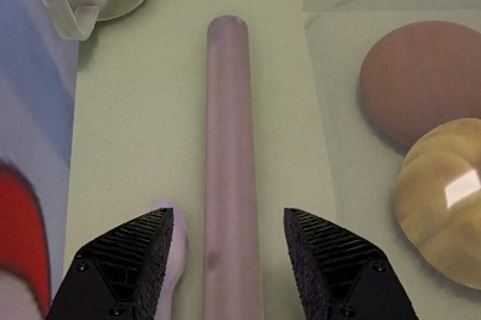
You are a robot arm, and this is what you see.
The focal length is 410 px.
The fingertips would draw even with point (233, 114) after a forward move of 61 mm.
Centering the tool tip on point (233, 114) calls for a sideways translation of 3 mm right.
